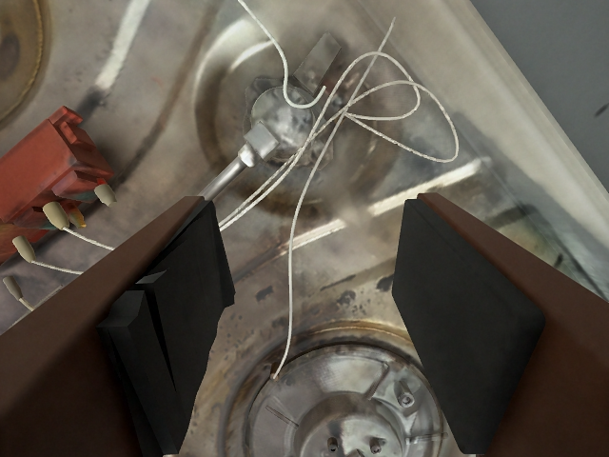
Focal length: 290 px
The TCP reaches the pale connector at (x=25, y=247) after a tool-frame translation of 12.7 centimetres to the left, 3.0 centimetres down and 5.7 centimetres forward.
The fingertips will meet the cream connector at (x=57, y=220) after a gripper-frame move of 11.0 centimetres to the left, 1.8 centimetres down and 5.9 centimetres forward.
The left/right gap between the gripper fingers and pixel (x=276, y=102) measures 1.4 centimetres to the left.
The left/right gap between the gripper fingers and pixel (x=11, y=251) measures 15.0 centimetres to the left.
